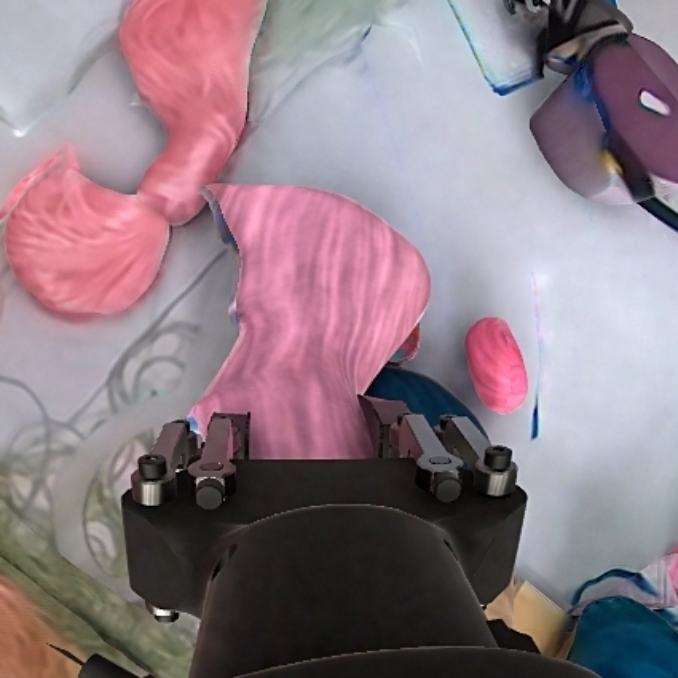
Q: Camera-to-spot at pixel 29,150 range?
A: Roughly 26.0 centimeters.
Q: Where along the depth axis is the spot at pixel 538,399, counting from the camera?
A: Roughly 33.6 centimeters.
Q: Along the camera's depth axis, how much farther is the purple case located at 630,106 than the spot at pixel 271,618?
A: Roughly 27.6 centimeters.
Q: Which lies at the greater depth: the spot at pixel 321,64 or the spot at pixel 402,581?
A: The spot at pixel 321,64.
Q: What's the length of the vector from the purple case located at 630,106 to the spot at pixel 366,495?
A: Roughly 36.0 centimeters.
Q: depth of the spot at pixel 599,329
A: Roughly 36.5 centimeters.
